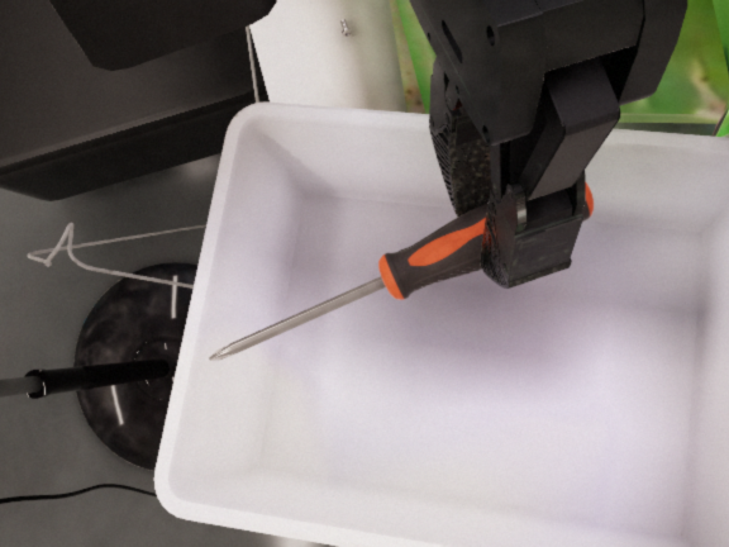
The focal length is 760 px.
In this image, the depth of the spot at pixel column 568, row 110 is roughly 215 mm.
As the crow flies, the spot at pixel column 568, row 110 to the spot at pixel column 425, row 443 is 298 mm.
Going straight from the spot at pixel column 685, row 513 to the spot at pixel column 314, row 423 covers 228 mm.
